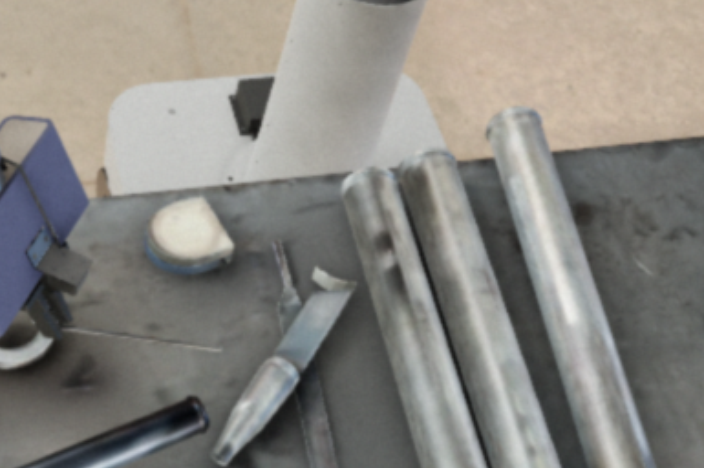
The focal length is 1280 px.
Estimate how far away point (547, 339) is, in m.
1.200
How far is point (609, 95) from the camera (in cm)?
266.8
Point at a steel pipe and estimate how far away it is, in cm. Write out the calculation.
Location: (554, 260)
Opposite edges: (576, 429), (635, 409)
Span in pixels = sqrt((635 - 576)^2 + (429 - 409)^2) = 62 px
Actual span ≈ 5.3 cm
Distance from the camera = focal length * actual span / span in pixels = 1280 * 5.3 / 62 = 109.4 cm
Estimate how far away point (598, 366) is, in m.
1.124
